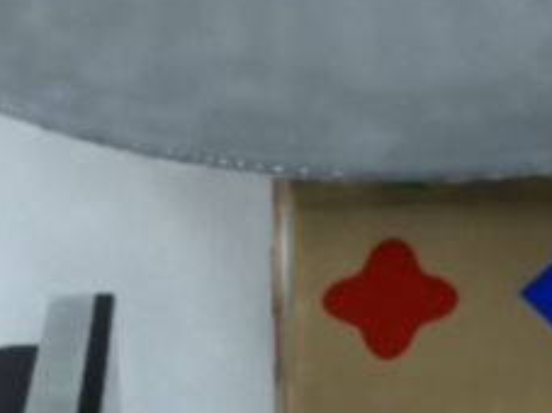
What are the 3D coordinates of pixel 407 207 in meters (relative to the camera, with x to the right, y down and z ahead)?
(0.011, 0.000, 0.129)

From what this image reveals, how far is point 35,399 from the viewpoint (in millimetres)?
129

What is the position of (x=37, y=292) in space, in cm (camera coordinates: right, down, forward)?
(-3.1, 1.1, 18.8)

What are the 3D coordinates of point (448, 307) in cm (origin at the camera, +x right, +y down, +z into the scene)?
(1.5, 0.9, 13.2)

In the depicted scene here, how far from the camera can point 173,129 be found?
9.5 centimetres

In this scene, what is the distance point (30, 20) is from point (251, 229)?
3.62 inches

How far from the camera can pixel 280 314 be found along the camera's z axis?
162 mm

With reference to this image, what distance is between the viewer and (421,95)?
0.099 m

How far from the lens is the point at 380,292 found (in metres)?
0.131

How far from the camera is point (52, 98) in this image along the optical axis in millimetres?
94

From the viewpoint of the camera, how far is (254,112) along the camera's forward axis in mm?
96

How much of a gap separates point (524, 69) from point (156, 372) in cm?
10.4

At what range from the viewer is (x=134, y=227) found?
0.186 meters

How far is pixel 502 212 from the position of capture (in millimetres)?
129
